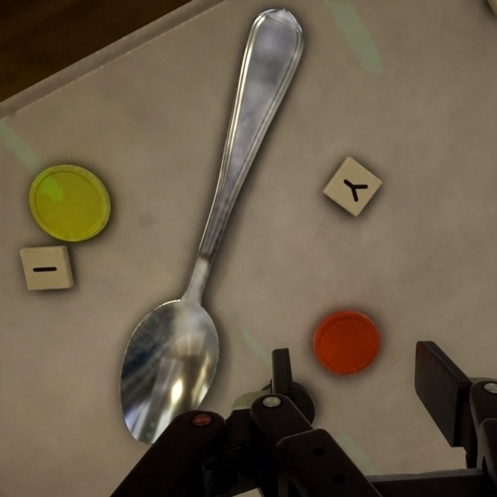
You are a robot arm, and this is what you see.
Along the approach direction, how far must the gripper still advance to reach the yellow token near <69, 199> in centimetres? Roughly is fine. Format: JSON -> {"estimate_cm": 4}
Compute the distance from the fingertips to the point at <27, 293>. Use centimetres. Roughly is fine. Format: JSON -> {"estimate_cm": 16}
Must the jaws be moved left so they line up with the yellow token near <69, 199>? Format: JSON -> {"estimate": true}
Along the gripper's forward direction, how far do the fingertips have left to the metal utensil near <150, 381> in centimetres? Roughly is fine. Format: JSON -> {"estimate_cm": 4}
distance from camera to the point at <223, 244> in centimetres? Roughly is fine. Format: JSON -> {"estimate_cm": 21}
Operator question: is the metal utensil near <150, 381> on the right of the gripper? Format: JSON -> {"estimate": false}
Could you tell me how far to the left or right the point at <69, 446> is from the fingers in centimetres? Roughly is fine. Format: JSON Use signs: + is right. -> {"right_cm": -14}
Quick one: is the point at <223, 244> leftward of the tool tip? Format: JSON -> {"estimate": true}
